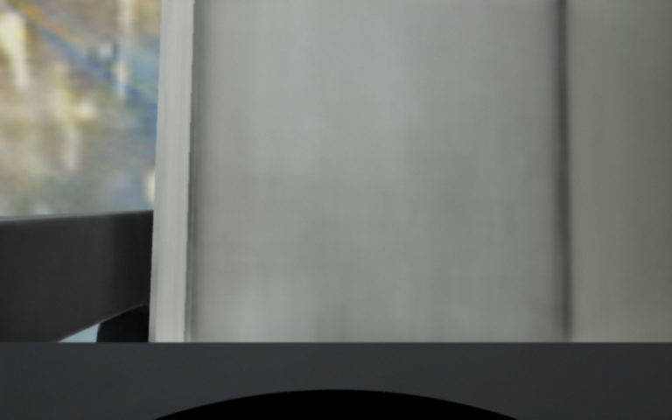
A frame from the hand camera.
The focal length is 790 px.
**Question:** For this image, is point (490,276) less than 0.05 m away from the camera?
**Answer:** No

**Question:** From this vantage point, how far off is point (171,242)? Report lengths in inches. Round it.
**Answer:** 3

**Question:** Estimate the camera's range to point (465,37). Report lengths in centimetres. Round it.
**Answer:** 11

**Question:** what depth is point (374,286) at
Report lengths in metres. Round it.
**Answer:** 0.11

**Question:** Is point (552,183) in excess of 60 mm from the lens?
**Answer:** Yes

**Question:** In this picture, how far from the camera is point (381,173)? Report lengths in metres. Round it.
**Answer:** 0.11

